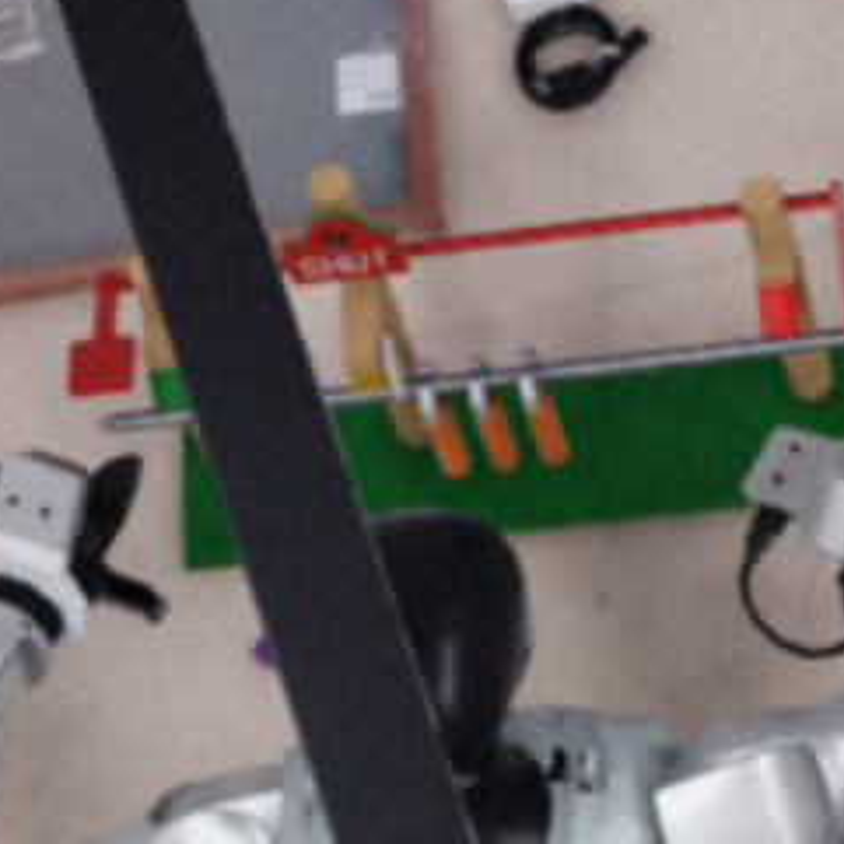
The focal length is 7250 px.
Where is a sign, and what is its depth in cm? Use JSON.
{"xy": [386, 243], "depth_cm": 405.3}
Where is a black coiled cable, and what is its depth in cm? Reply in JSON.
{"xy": [590, 89], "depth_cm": 437.5}
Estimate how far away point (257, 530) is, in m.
2.81
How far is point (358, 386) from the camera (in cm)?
411.4
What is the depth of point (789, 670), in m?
4.16
